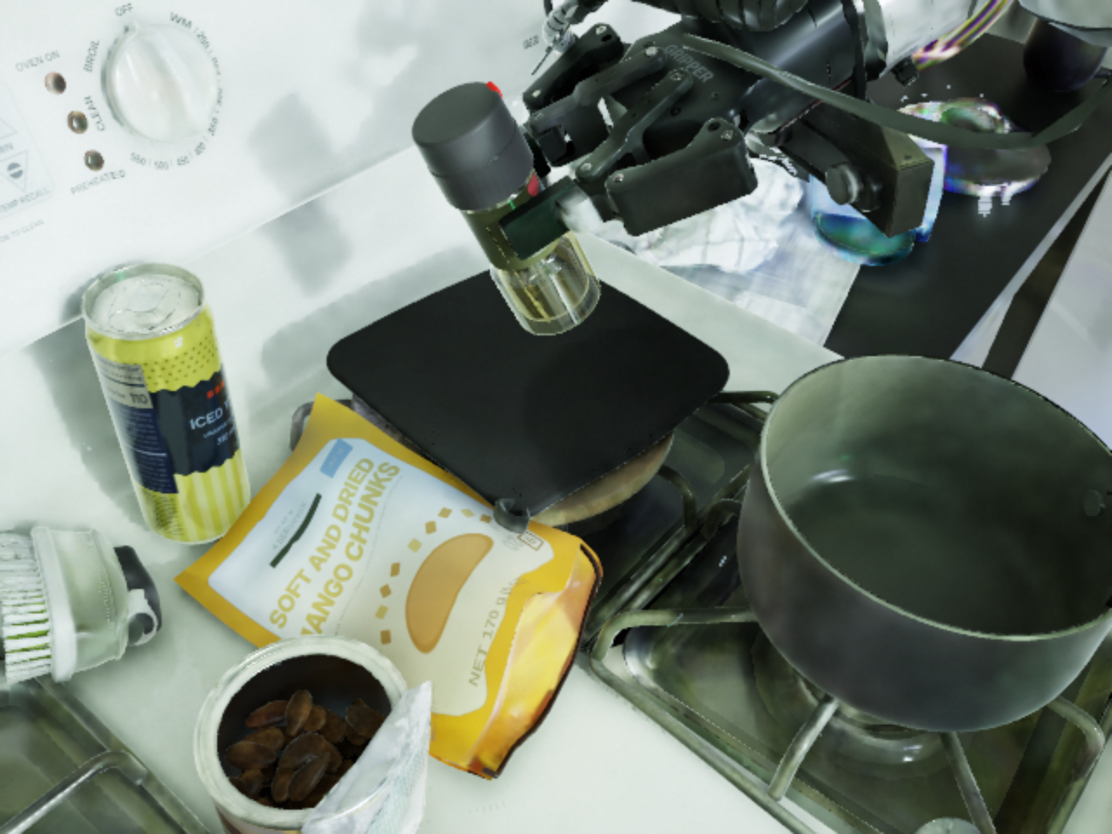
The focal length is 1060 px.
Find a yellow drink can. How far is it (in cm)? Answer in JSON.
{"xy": [148, 303], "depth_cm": 48.1}
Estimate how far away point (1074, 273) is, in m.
1.818
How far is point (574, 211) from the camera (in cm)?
44.9
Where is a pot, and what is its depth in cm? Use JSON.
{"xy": [921, 525], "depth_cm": 54.7}
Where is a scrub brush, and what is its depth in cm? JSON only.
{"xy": [47, 572], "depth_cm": 50.2}
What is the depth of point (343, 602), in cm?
51.0
